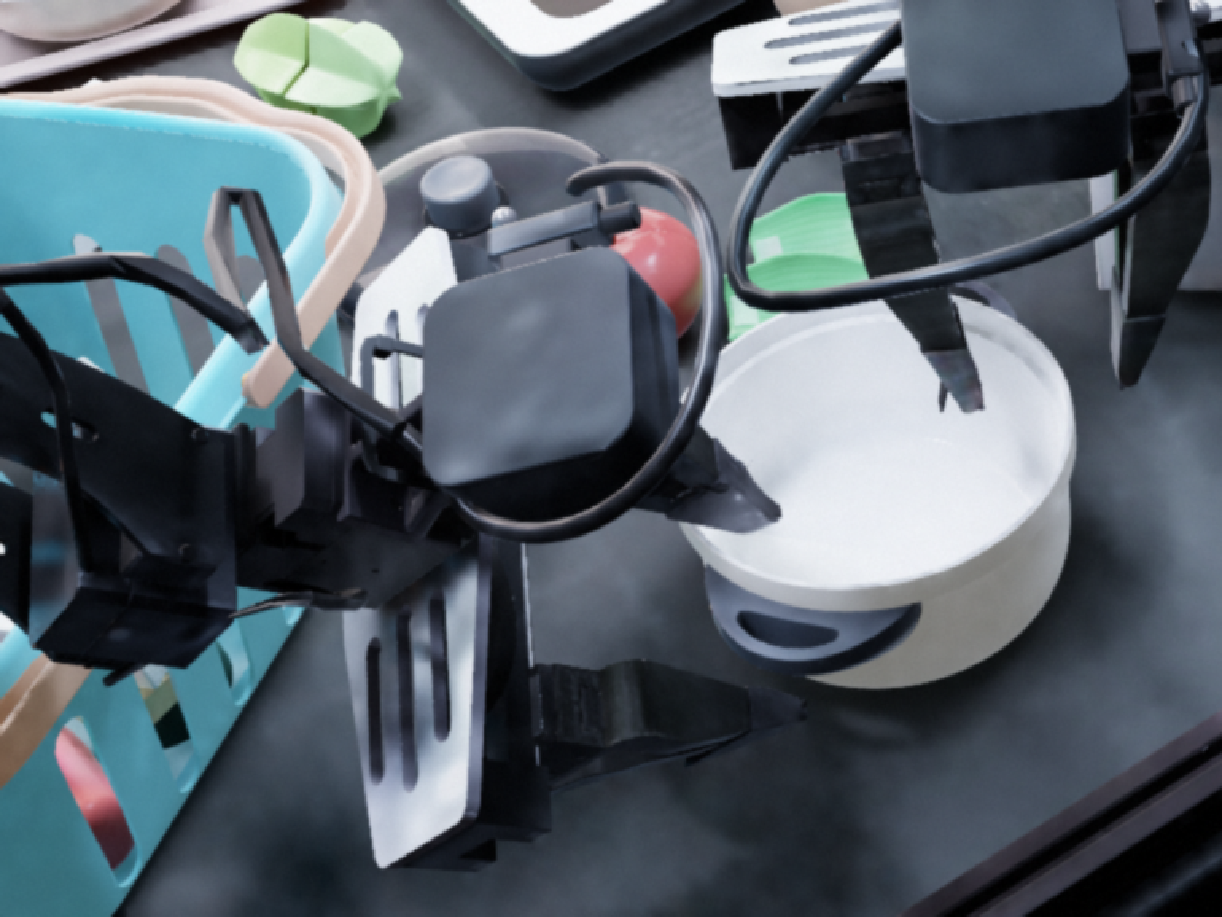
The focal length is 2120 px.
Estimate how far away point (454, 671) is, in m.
0.466
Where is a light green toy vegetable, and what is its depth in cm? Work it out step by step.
Position in the image: (358, 96)
Endpoints: (308, 62), (399, 92)
Size in the image = sqrt((399 - 308)**2 + (92 - 62)**2) = 96 px
Actual size ~ 3.6 cm
Distance = focal length * actual size / size in the image = 2120 * 3.6 / 96 = 79.5 cm
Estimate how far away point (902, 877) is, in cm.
56.2
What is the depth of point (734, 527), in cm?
57.9
